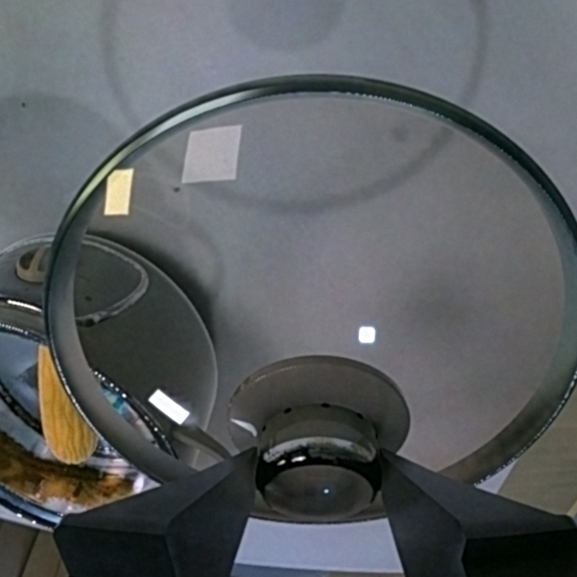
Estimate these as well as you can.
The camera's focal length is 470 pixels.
What's the distance between the spot at pixel (x=221, y=67) and the clear glass pot lid @ (x=166, y=329)? Answer in centimeters. Just the number.
Answer:
21.3
Which has more distance from the camera: the spot at pixel (x=170, y=497) or the clear glass pot lid @ (x=166, y=329)?
Answer:
clear glass pot lid @ (x=166, y=329)
Please estimate how far the spot at pixel (x=68, y=124) lies from the spot at pixel (x=75, y=52). Answer in centimeters. Just the number.
Answer:
5.5
Work out how far the spot at pixel (x=248, y=55) is from the camera's viewpoint. Answer in centimeters. Just the number.
Answer:
28.7
The spot at pixel (x=367, y=59) or the spot at pixel (x=546, y=517): which one is nearer the camera?
Answer:
spot at pixel (x=546, y=517)
How much distance separates the camera from the spot at pixel (x=221, y=67)? Answer in centimeters. Just the number.
Answer:
29.2
